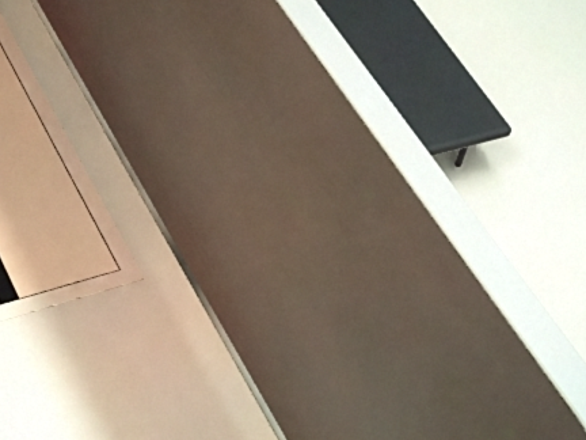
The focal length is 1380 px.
Question: Can you tell me whether point (463, 330) or point (566, 235) is closer to the camera?
Answer: Point (463, 330).

Question: how much deeper in the frame is point (455, 15) than point (244, 203)
Answer: 41.8 cm.

Question: Report the point-to-point distance between point (566, 235) and point (185, 53).
Answer: 38.6 cm.

Question: How far back from the lens is point (353, 67)?
Answer: 67.5 cm.

Question: How far is point (455, 15) located from point (83, 93)?
Answer: 34.9 cm.

Question: Give me the range from the camera to point (185, 53).
Answer: 85.4 cm.

Question: What's the depth of point (83, 93) in this frame?
Answer: 112.4 cm.

